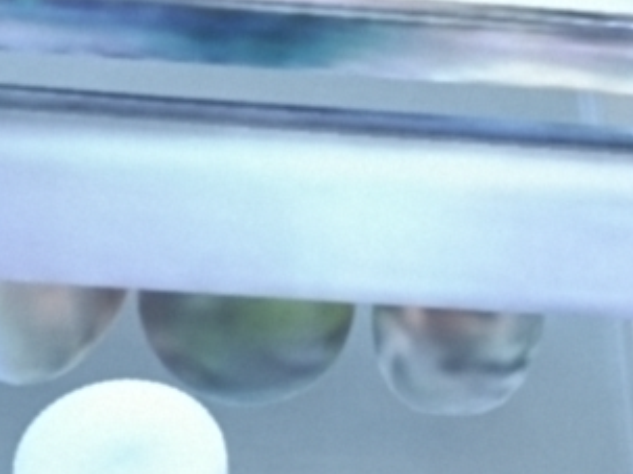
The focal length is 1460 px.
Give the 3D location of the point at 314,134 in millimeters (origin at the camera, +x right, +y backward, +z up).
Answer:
(0, -306, 21)

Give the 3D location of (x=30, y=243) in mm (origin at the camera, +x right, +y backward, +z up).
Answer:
(-61, -320, -1)

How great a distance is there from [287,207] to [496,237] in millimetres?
45

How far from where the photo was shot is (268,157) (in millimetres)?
308

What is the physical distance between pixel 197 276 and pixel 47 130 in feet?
0.146

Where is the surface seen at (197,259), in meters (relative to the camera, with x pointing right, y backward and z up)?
(-0.026, -0.319, -0.005)

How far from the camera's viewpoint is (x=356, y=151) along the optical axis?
1.006 ft

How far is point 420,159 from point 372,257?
0.99 inches

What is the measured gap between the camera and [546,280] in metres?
0.317

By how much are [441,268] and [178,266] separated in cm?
5.7

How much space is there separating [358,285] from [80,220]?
0.061 m

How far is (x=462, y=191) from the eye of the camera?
12.17 inches

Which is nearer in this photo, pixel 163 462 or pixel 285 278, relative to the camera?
pixel 163 462

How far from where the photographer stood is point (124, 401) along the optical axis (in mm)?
214

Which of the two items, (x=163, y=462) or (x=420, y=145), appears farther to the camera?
(x=420, y=145)

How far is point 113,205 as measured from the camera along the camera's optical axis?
315 millimetres

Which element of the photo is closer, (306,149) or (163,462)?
(163,462)

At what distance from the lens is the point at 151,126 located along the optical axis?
1.007ft

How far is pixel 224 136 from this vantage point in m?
0.307

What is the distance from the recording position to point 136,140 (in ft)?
1.012
